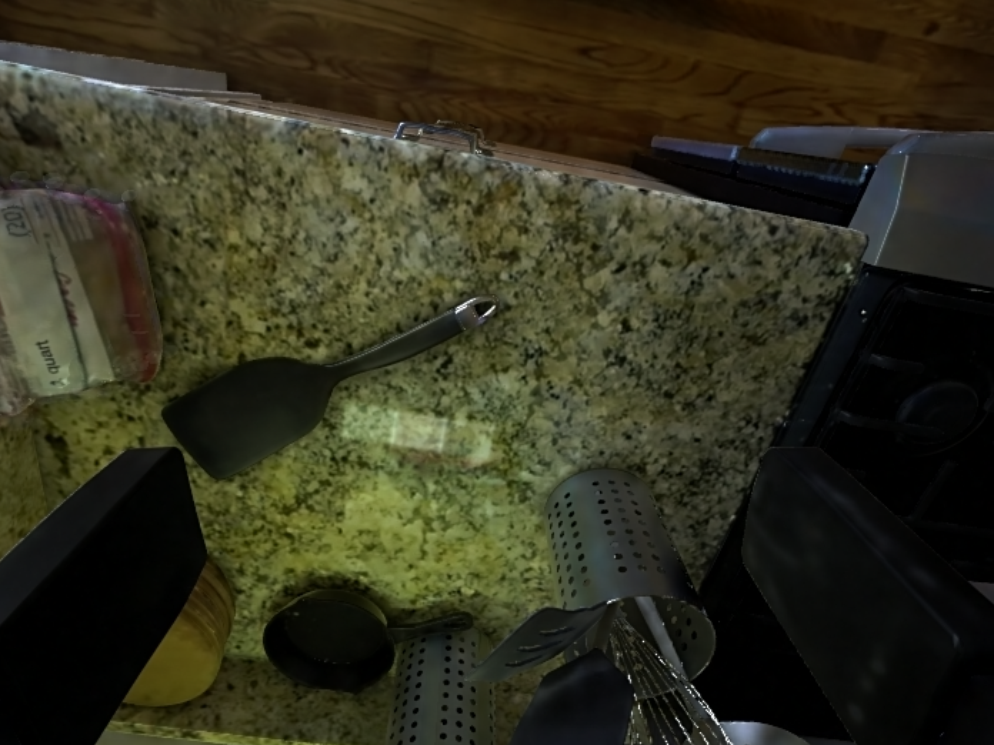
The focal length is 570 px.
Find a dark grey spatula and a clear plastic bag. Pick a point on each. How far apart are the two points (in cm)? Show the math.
Dark grey spatula: at (571, 715), depth ≈ 40.0 cm
Clear plastic bag: at (86, 296), depth ≈ 45.5 cm
Offset across the image ≈ 48.5 cm
Depth offset = 45.5 - 40.0 = 5.5 cm
Total distance = √(offset across the image² + depth offset²) = √(48.5² + 5.5²) = 48.8 cm
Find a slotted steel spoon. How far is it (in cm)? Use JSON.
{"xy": [770, 734], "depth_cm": 43.7}
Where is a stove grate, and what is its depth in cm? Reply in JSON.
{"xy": [894, 310], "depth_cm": 49.8}
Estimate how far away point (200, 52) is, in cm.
120.9
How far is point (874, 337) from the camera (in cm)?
51.2
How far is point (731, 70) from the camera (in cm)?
121.0
